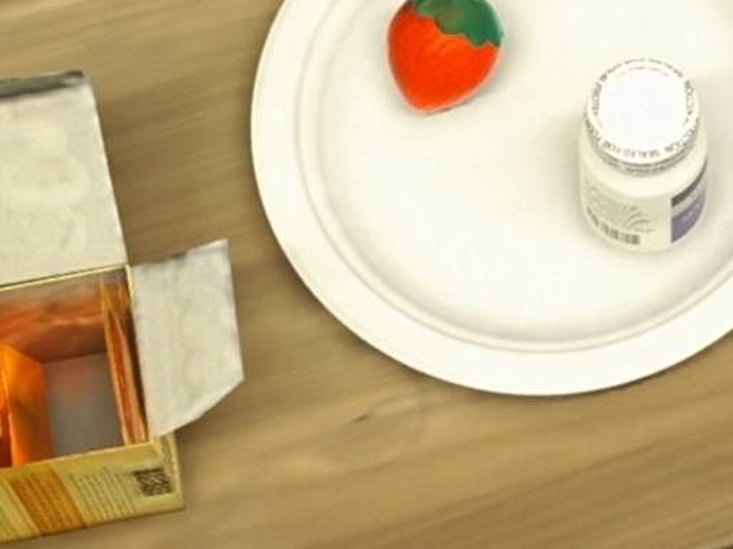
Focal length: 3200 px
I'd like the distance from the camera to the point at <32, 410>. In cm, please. 116 cm.
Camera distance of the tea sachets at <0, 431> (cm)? 113 cm.
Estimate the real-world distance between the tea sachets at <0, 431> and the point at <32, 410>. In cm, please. 3 cm.
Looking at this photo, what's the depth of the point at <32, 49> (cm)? 124 cm.
